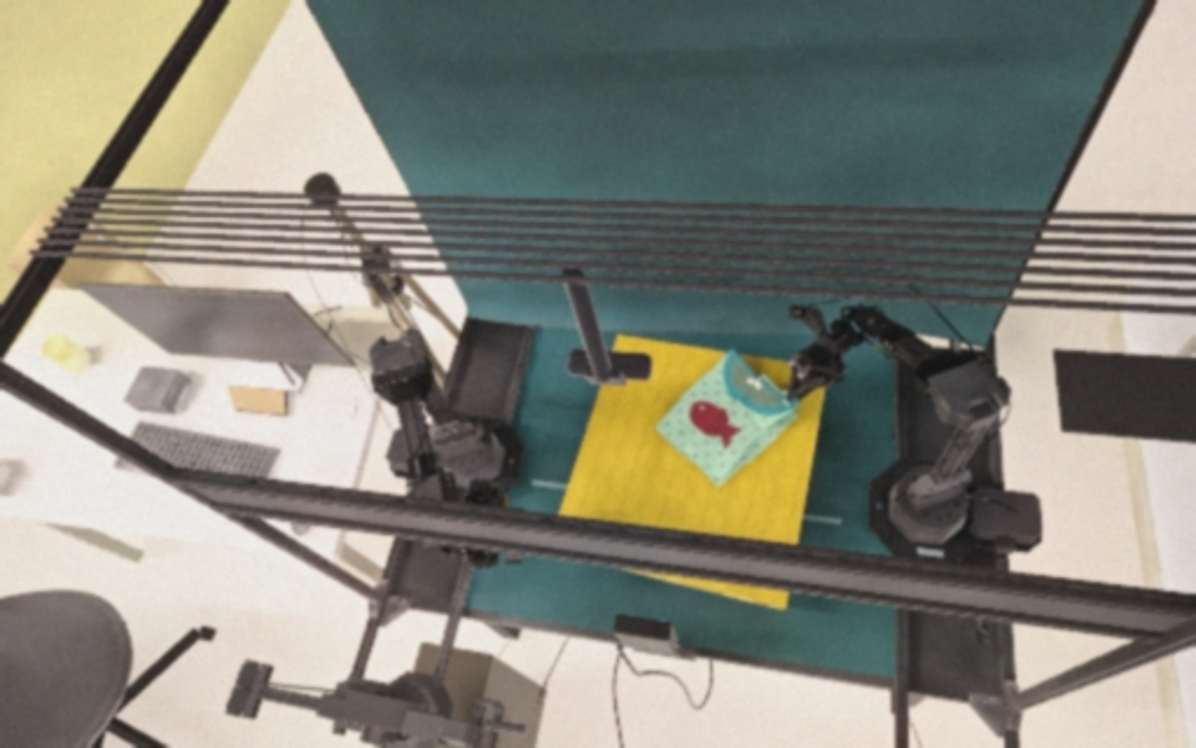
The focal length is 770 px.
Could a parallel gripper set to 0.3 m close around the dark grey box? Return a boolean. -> true
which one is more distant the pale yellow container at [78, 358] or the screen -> the pale yellow container
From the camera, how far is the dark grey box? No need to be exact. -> about 1.9 m
